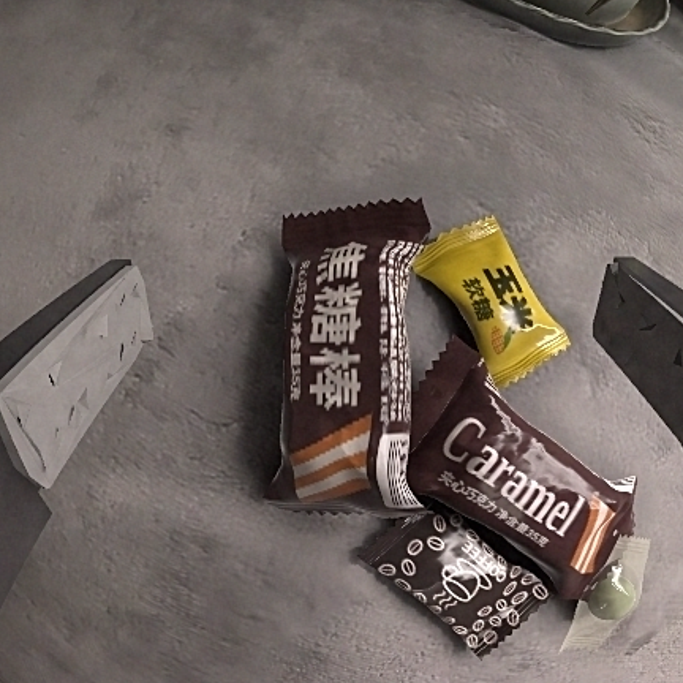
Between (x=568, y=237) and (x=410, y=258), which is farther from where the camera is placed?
(x=568, y=237)

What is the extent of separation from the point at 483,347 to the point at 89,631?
15.6cm

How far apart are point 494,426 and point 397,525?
38 millimetres

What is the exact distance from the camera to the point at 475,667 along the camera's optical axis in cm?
11.1

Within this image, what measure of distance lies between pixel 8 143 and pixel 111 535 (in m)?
0.152

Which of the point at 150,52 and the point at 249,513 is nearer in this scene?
the point at 249,513

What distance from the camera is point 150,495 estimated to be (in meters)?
0.117

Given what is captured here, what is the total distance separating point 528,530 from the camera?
100 millimetres

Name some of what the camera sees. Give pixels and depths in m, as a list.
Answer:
- small dark brown wrapper (456, 590): 0.107 m
- small yellow candy packet (489, 302): 0.117 m
- brown chocolate bar (348, 369): 0.098 m

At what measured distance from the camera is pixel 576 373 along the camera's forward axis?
0.126m

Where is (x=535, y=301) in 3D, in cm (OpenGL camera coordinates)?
(5.6, 1.0, -11.9)

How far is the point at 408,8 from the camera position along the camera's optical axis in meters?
0.145

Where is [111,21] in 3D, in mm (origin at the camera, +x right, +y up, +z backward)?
(-109, 136, -142)

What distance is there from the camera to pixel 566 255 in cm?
13.1

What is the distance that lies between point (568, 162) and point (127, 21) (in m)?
0.196

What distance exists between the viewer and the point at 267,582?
0.115 m

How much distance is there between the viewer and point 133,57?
0.457ft

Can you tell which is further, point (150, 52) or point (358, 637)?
point (150, 52)
